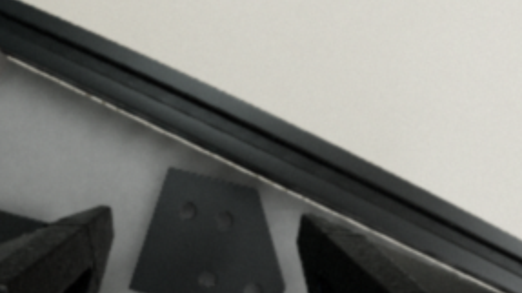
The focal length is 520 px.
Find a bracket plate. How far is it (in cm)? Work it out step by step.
Position in the image: (230, 262)
Edge pixels: (149, 228), (277, 261)
Apparent span = sqrt((277 - 149)^2 + (261 - 228)^2) = 132 px
Real span ≈ 4.9 cm
Depth = focal length * real span / apparent span = 520 * 4.9 / 132 = 19.3 cm
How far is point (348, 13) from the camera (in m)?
0.969
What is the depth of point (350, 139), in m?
0.941
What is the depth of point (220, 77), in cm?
95.5
